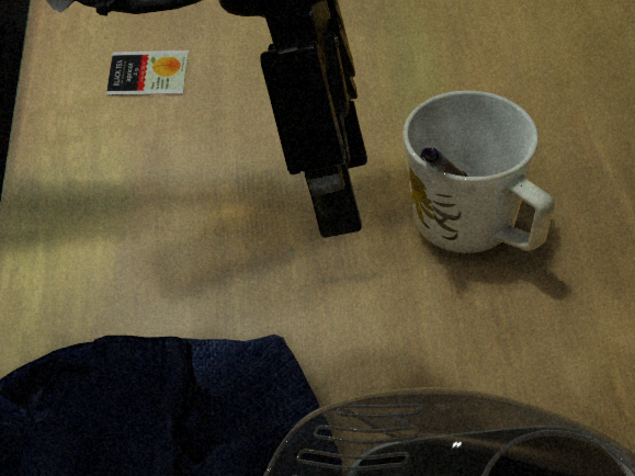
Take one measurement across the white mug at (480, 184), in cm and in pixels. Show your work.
Actual size ≈ 11.6 cm
Opposite edges: (467, 91), (489, 248)
Apparent size = √((489 − 467)² + (248 − 91)²) = 159 px
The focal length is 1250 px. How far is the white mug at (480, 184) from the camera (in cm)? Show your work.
Distance from the camera = focal length × actual size / apparent size = 1250 × 11.6 / 159 = 91.2 cm
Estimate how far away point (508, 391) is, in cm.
84.4
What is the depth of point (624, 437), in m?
0.821
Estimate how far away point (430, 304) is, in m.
0.894
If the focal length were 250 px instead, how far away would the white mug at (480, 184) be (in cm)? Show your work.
Distance from the camera = focal length × actual size / apparent size = 250 × 11.6 / 159 = 18.2 cm
